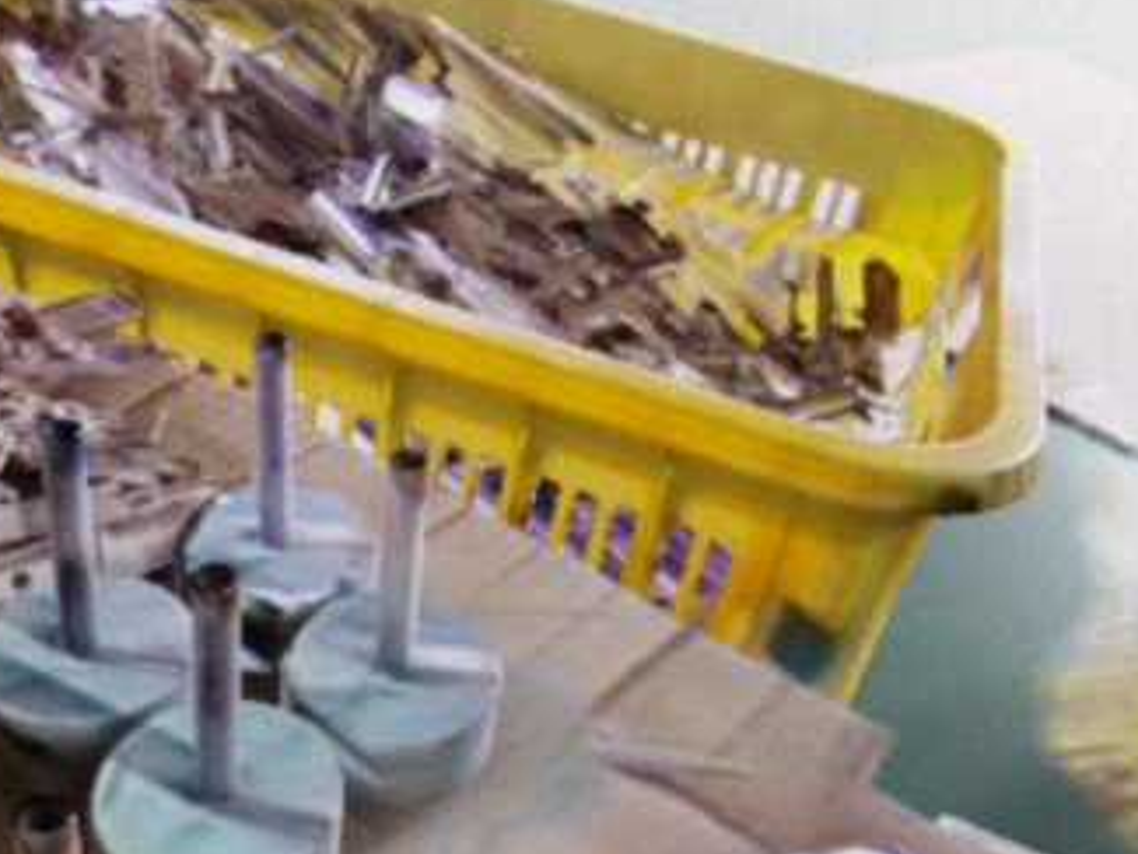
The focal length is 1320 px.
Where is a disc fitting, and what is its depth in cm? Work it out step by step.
Position in the image: (341, 677)
Endpoints: (280, 675), (461, 611)
Apparent size = √((461 − 280)² + (675 − 611)²) = 192 px
Actual size ≈ 5.5 cm
Distance = focal length × actual size / apparent size = 1320 × 5.5 / 192 = 37.8 cm
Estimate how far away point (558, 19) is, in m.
1.035
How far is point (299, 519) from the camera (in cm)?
40.6
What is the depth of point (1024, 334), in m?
0.661
